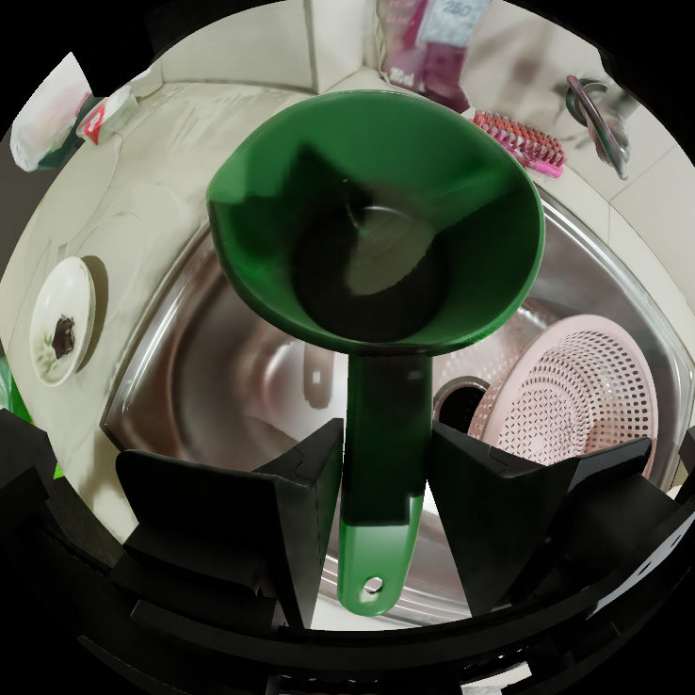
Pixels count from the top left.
Operator: Roughly how far is the white dish at (60, 301) from the green plastic dipper at (401, 203) in the actual scene?
Robot: approximately 33.9 centimeters
Operator: Which is nearer in depth, the chrome tap handle at (616, 166) or the dark brown scrap at (61, 347)?
Robot: the chrome tap handle
Operator: Which is closer: the white dish at (60, 301), the spot at pixel (379, 511)?
Robot: the spot at pixel (379, 511)
Operator: Give me the depth of the green plastic dipper at (401, 203).
Robot: approximately 19.7 centimeters
Operator: Pick the farther one: the pink plastic colander at (508, 386) or the spot at pixel (601, 312).
Robot: the spot at pixel (601, 312)
Operator: Which one is less deep in the scene, the spot at pixel (463, 147) or the spot at pixel (379, 192)?
Robot: the spot at pixel (463, 147)
